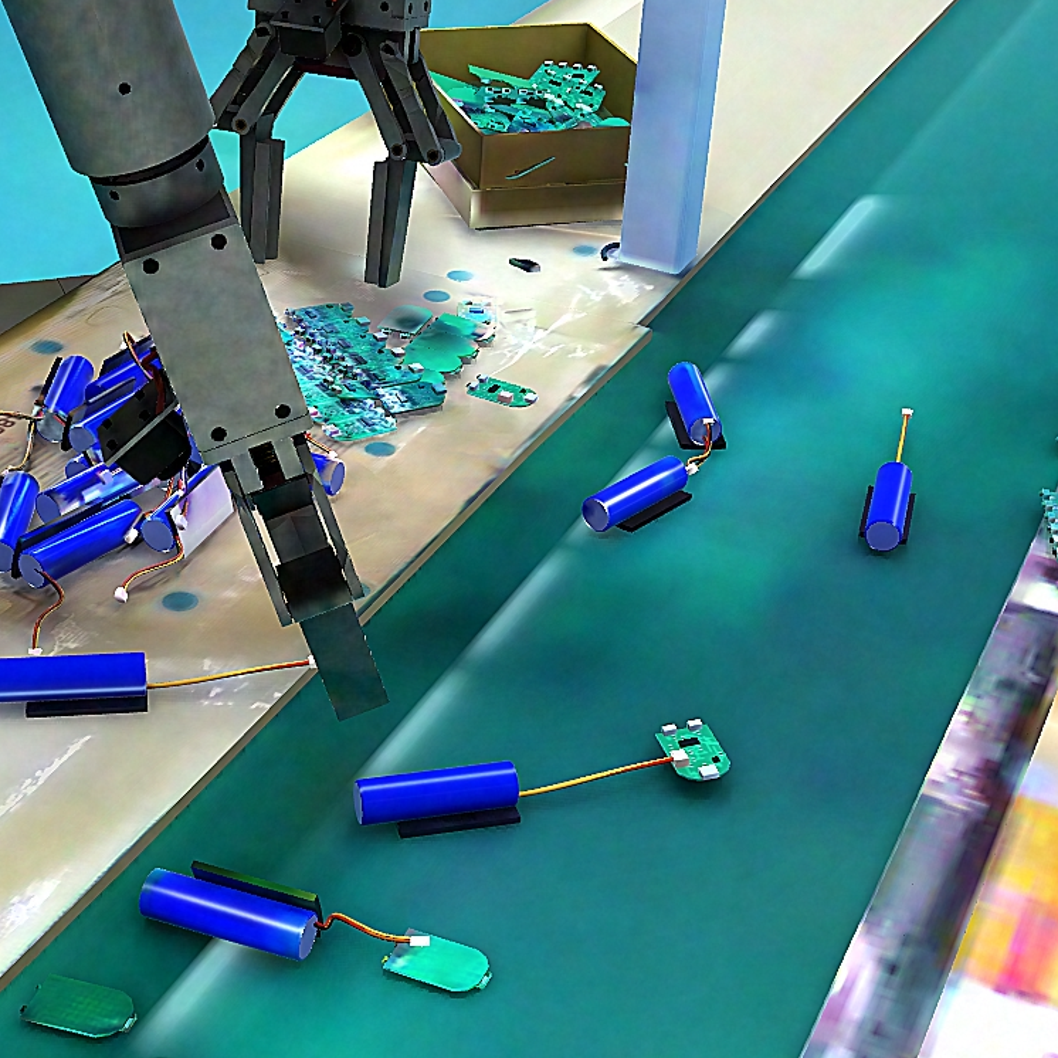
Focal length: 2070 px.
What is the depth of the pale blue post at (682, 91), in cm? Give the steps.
Real size ≈ 5.3 cm
Opposite edges: (635, 87), (714, 95)
Size in pixels = sqrt((714 - 635)^2 + (95 - 87)^2) = 79 px
Depth = focal length * real size / size in pixels = 2070 * 5.3 / 79 = 138.9 cm
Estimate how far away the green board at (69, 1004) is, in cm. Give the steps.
Real size ≈ 3.8 cm
Opposite edges: (34, 996), (134, 1020)
Size in pixels = sqrt((134 - 34)^2 + (1020 - 996)^2) = 103 px
Depth = focal length * real size / size in pixels = 2070 * 3.8 / 103 = 76.4 cm
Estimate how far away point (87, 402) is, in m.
1.100
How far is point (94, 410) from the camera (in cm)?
110.9
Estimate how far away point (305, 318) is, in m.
1.254
